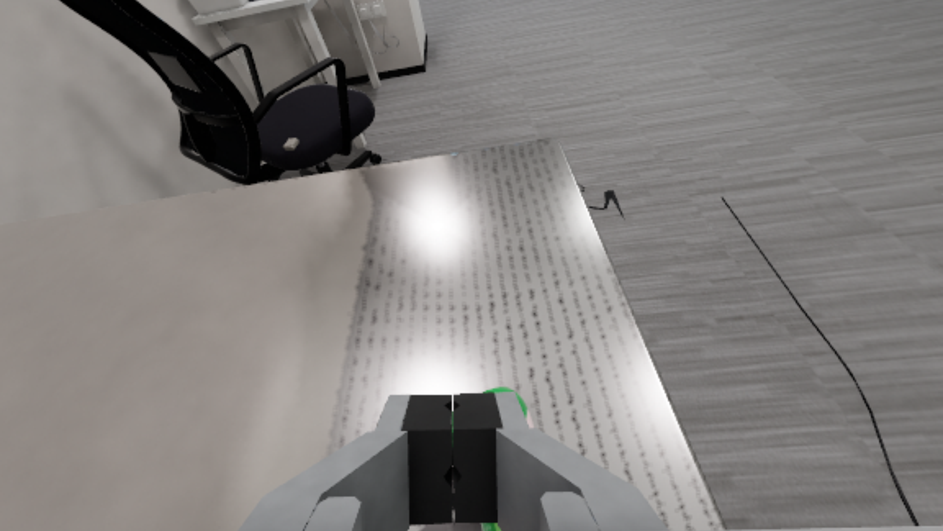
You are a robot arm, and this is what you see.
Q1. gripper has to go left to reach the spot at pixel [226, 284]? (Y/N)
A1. Y

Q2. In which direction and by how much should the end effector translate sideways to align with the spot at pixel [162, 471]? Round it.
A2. My estimate is 20 cm to the left.

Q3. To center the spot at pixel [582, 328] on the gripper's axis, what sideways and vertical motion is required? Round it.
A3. Go 9 cm to the right and 2 cm down.

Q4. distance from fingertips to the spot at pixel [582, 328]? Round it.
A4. Looks like 18 cm.

